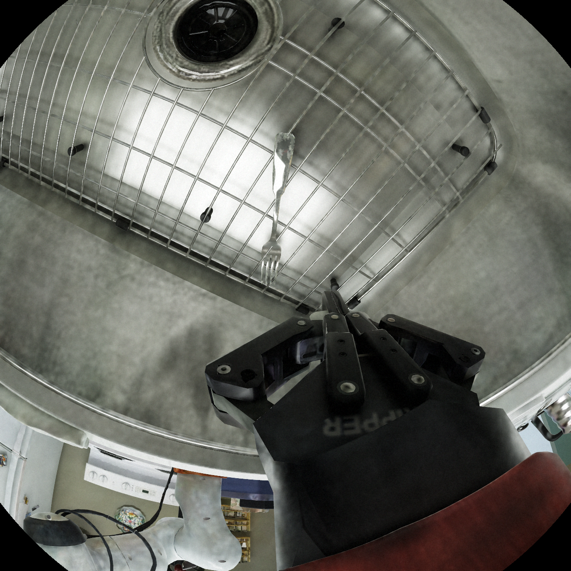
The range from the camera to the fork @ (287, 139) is 7.7 inches.
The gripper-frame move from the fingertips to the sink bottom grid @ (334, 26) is 0.4 inches right, 9.2 inches up and 1.4 inches forward.
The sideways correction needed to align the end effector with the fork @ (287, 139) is 1.1 inches left.
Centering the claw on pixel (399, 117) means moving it 3.5 inches right and 6.6 inches up.
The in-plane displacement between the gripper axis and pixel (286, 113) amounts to 1.1 inches left and 6.3 inches up.
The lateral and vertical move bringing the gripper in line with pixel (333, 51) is 0.6 inches right and 8.9 inches up.
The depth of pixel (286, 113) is 8.0 inches.
